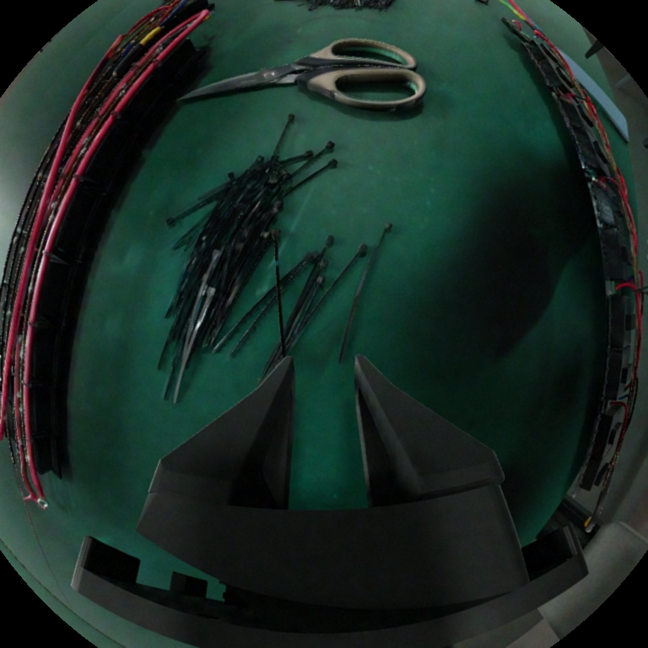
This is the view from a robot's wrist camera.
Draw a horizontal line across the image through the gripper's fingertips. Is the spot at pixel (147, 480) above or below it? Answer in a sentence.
The spot at pixel (147, 480) appears below the gripper's fingertips in the image.

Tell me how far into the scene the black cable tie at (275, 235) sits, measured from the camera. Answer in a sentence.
The depth of the black cable tie at (275, 235) is 14.2 centimetres.

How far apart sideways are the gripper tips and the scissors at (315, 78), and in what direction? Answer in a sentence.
I need to move sideways to line up with the scissors, and the move is 0.4 centimetres left.

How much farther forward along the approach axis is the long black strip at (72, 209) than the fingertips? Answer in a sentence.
Looking down the gripper's axis, the fingertips are behind the long black strip at (72, 209) by 5.3 centimetres.

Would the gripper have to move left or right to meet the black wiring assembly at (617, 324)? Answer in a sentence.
Measured against the claw, the black wiring assembly at (617, 324) lies right.

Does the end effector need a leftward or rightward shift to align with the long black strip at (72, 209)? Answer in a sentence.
In this image, the long black strip at (72, 209) sits on the gripper's left.

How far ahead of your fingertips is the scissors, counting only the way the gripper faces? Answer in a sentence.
Counting only the direction the gripper points, the scissors are ahead of the jaw tips by 11.5 centimetres.

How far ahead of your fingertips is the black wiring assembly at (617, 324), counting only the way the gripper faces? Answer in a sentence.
Only counting the approach direction, the black wiring assembly at (617, 324) is forward of the fingertip plane by 1.3 centimetres.

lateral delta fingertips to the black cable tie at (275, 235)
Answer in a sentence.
The lateral offset of the black cable tie at (275, 235) from the gripper fingertips is 2.6 centimetres left.

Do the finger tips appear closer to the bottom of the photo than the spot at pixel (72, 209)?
Yes.

